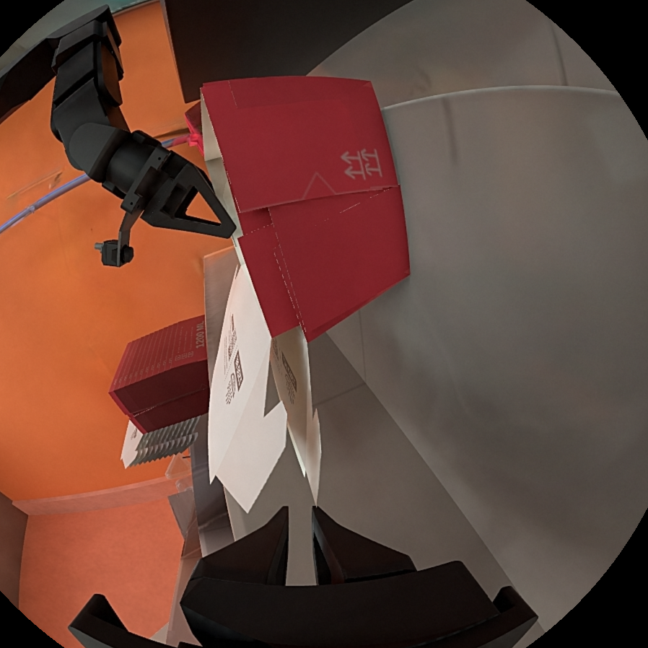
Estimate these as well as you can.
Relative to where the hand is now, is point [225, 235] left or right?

The answer is left.

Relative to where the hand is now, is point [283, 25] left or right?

The answer is left.

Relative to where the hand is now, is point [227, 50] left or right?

The answer is left.

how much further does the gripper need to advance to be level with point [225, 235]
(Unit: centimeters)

About 12.5 centimeters, forward only.

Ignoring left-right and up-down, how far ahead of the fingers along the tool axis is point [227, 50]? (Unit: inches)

Still 2.2 inches.

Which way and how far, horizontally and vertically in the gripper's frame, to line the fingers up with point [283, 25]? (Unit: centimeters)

Move the gripper 1.4 centimeters left and 39.4 centimeters up.

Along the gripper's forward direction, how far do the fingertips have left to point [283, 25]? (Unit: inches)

Around 0.9 inches forward.

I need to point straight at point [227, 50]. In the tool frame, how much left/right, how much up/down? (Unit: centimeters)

It's 7.7 centimeters left and 40.1 centimeters up.

